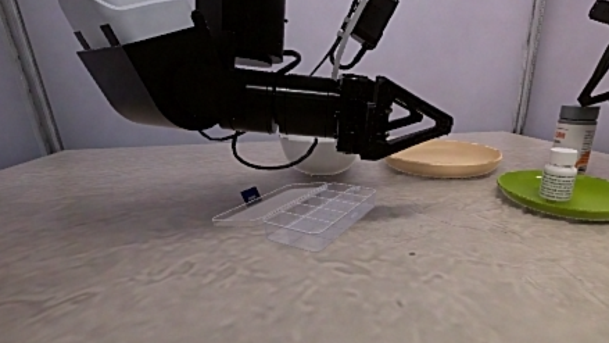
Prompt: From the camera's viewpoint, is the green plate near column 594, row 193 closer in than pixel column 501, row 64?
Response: yes

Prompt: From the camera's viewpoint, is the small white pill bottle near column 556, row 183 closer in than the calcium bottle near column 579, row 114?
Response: yes

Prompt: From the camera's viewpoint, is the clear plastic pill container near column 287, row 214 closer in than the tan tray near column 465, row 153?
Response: yes

